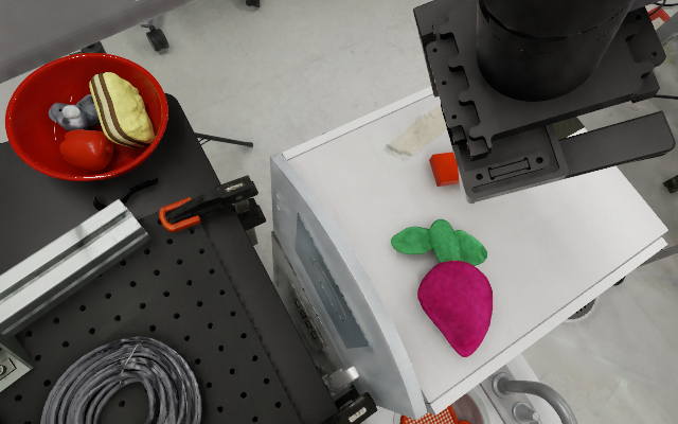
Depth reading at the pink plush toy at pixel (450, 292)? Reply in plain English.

The pink plush toy at pixel (450, 292) sits about 32.2 cm away.

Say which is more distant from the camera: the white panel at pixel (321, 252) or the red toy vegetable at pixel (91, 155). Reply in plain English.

the red toy vegetable

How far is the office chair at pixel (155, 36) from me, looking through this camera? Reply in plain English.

Around 131.7 cm.

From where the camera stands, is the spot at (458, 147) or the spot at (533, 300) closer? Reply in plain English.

The spot at (458, 147) is nearer.

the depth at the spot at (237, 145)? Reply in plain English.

The depth is 128.8 cm.

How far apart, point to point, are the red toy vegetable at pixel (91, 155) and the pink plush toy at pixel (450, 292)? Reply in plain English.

About 39.5 cm, straight-line.

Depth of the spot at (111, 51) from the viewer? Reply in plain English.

Roughly 134.6 cm.

